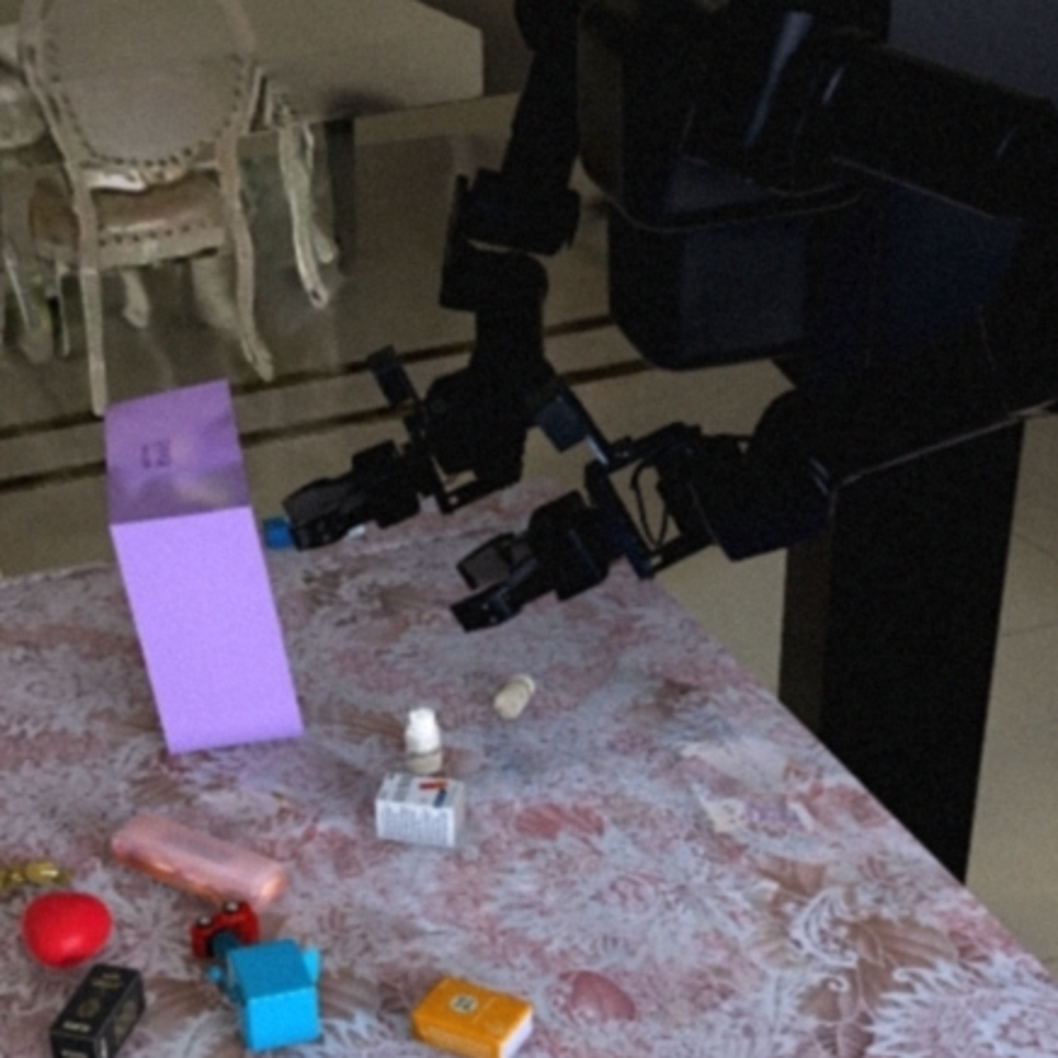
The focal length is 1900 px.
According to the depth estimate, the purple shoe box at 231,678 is 1.72 meters from the camera.
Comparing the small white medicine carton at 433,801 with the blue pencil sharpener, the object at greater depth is the small white medicine carton.
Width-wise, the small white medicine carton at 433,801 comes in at 0.08 meters.
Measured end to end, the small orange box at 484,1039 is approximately 0.08 meters.
